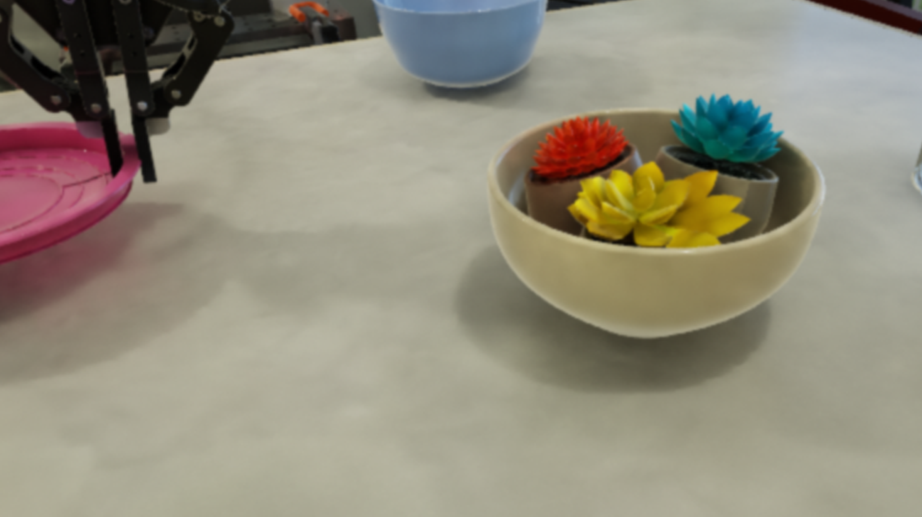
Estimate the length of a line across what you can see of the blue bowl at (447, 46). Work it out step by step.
Physical size ~ 13.3 cm
Edge pixels: (380, 29), (542, 29)
Size in pixels = 542 - 380 = 162 px
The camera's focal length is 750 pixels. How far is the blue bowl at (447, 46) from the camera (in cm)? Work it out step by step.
Distance = focal length * physical size / size in pixels = 750 * 13.3 / 162 = 61.6 cm
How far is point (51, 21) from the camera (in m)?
0.378
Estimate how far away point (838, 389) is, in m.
0.329
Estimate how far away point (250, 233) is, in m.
0.457
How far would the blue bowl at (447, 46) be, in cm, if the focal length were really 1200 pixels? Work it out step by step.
Distance = focal length * physical size / size in pixels = 1200 * 13.3 / 162 = 98.5 cm
